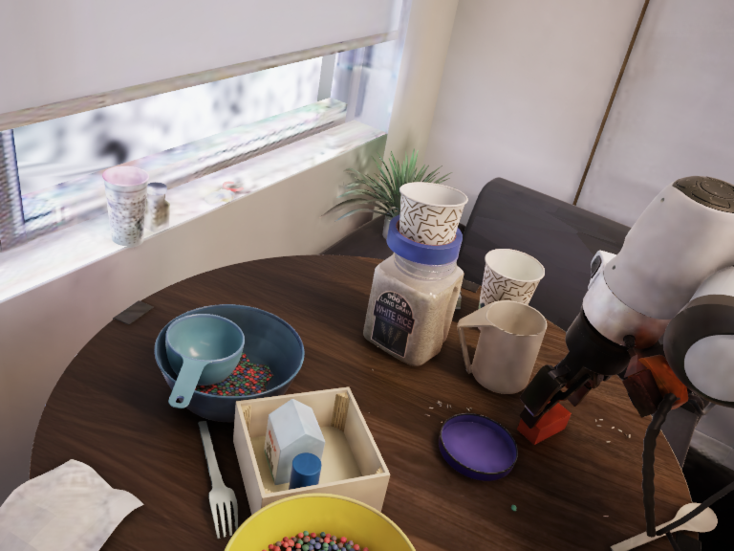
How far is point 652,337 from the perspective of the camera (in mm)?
690

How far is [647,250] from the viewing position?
2.100 ft

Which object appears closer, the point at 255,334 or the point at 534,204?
the point at 255,334

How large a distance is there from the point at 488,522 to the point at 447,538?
0.053 meters

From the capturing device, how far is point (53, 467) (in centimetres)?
69.8

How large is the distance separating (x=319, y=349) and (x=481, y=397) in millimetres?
227

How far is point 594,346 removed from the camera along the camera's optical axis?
28.39 inches

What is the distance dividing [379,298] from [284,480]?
0.943 ft

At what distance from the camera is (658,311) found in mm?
664

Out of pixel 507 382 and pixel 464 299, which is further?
pixel 464 299

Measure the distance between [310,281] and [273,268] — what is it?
65 millimetres

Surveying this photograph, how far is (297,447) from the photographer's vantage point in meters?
0.694

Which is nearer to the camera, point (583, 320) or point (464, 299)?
point (583, 320)

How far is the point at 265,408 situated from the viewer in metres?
0.748

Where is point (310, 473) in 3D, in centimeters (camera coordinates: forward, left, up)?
(65.9, 5.6, -19.4)

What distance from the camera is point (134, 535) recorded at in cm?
64.7

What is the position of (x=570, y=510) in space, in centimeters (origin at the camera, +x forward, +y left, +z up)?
(75.6, -22.7, -26.2)

